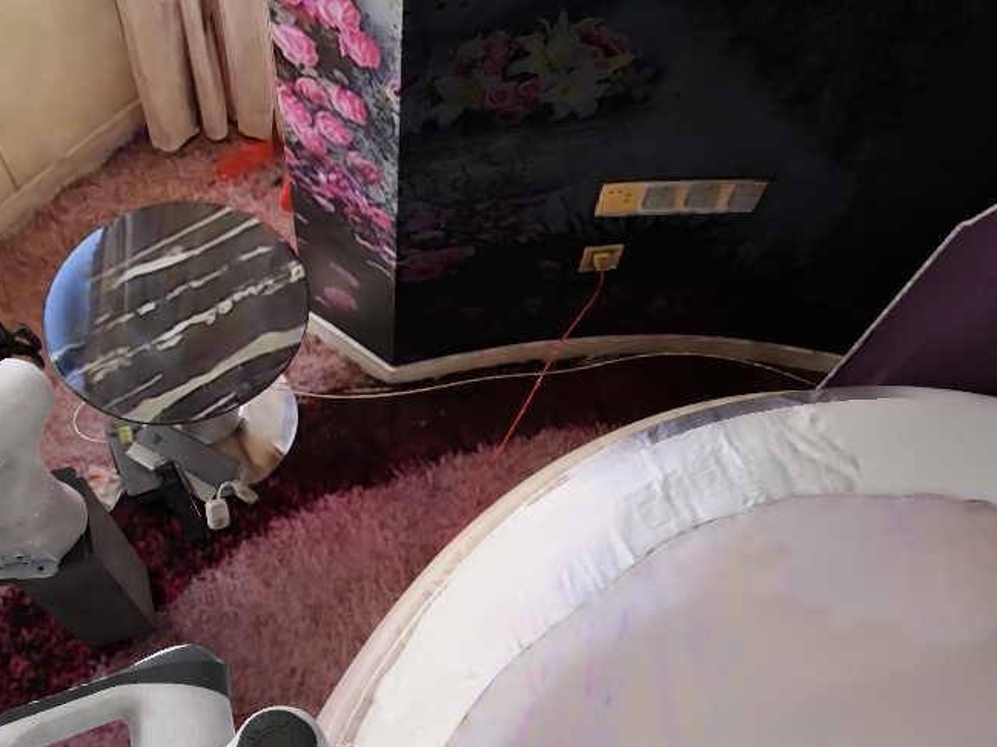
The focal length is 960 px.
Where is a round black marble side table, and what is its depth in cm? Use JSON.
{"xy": [217, 311], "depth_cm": 181.9}
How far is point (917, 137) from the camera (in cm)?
172.0
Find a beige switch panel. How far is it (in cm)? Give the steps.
Position in the image: (639, 203)
Edges: (597, 200), (761, 195)
Apparent span = √((761 − 597)² + (200 − 195)²) = 164 px
Physical span ≈ 32.3 cm
Depth = focal length × physical span / apparent span = 960 × 32.3 / 164 = 189.1 cm
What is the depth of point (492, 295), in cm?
211.0
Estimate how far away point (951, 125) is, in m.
1.684
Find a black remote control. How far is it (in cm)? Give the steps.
Position in the image: (172, 481)
Edges: (162, 462), (198, 539)
Apparent span = √((198 − 162)² + (539 − 462)²) = 85 px
Physical span ≈ 18.7 cm
Depth = focal length × physical span / apparent span = 960 × 18.7 / 85 = 211.2 cm
